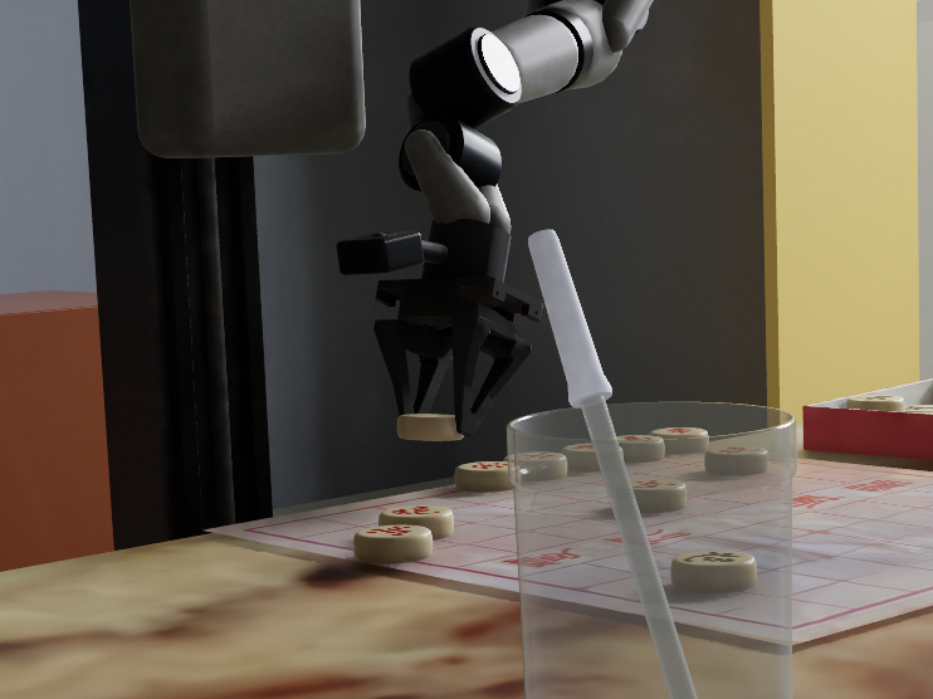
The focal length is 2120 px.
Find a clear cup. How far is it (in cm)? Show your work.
Position in the image: (673, 653)
Opposite edges: (522, 639), (791, 639)
Size in pixels = 791 − 522 = 269 px
True size ≈ 7.7 cm
Distance from the camera = focal length × true size ÷ size in pixels = 2120 × 7.7 ÷ 269 = 60.7 cm
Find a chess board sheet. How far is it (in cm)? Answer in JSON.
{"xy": [897, 558], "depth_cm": 119.5}
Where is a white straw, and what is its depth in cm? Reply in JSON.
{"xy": [567, 326], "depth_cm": 63.9}
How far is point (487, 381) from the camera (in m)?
1.453
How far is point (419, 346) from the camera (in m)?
1.472
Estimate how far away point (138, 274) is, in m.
1.733
